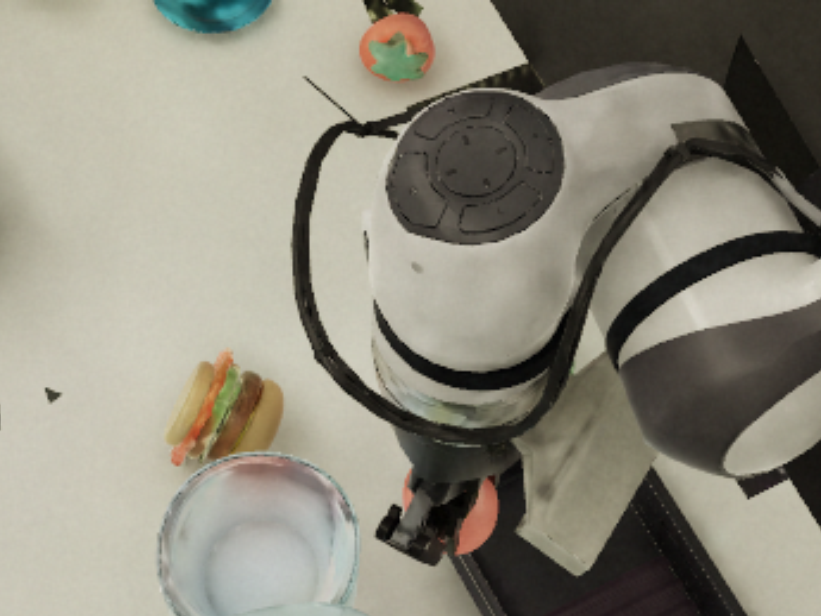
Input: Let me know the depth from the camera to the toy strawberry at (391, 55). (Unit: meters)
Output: 1.38
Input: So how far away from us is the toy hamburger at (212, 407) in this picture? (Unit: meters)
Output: 1.20
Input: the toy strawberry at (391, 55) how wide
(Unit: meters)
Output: 0.06
